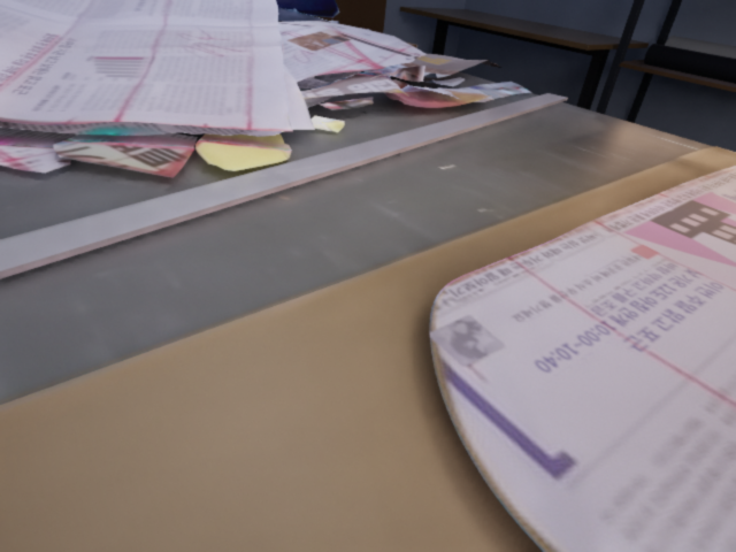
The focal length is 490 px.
The distance from the camera to the long metal ruler at (153, 211) is 9 inches.
In this photo, of the surface at (171, 190) and the paper scrap at (429, 99), the more distant one is the paper scrap at (429, 99).
Of the surface at (129, 529) and the surface at (63, 191), the one nearer the lens is the surface at (129, 529).
Measured in 3D, the distance from the paper scrap at (429, 99) to the long metal ruler at (153, 211) is 12 inches.
